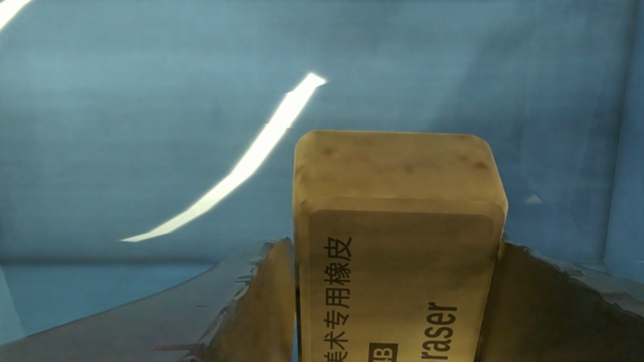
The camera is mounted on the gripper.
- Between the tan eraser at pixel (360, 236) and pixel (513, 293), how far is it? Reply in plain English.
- They're about 1.7 cm apart.
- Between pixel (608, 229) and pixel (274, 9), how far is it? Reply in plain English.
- They're about 8.3 cm apart.
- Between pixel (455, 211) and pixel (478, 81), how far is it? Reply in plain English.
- They're about 7.5 cm apart.
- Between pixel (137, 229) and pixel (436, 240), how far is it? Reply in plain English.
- They're about 9.3 cm apart.
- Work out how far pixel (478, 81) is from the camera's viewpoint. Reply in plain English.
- It's 14.3 cm away.
